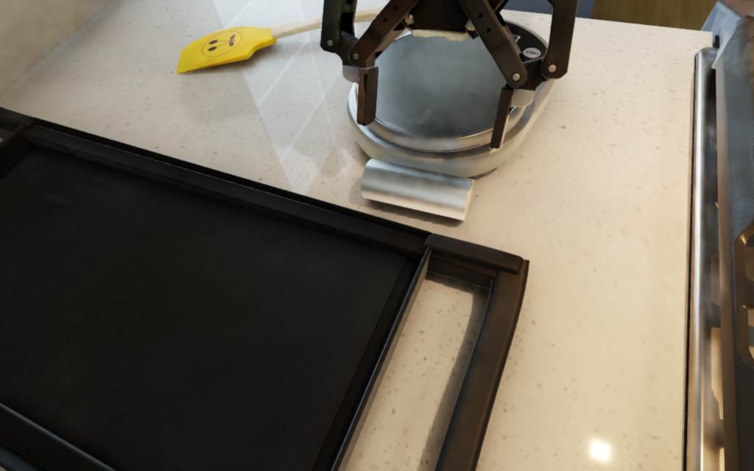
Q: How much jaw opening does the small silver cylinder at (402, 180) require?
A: 30 mm
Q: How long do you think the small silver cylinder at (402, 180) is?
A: 85 mm
